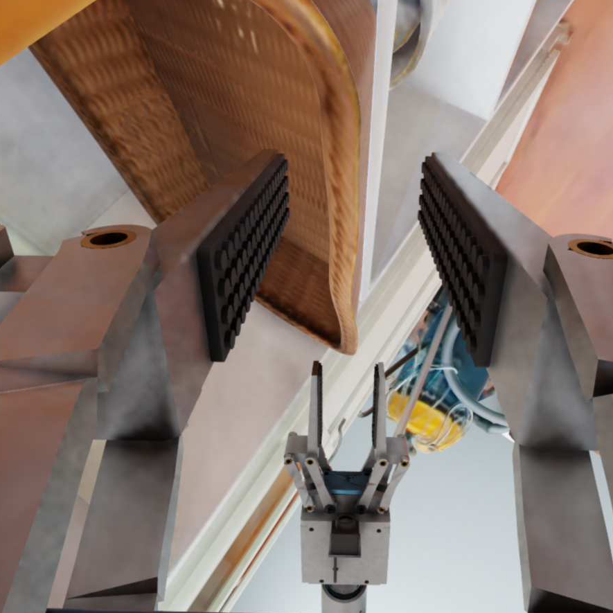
Identify whether the surface at (255, 24) is left or right of the gripper in the image.
Left for the surface at (255, 24).

For a straight-on approach to the surface at (372, 34), what lateral and vertical repositioning does the gripper need first?
About 0.6 cm right and 4.4 cm up.

What's the approach-axis offset to the surface at (255, 24) from the fingertips?
It's 11.6 cm.

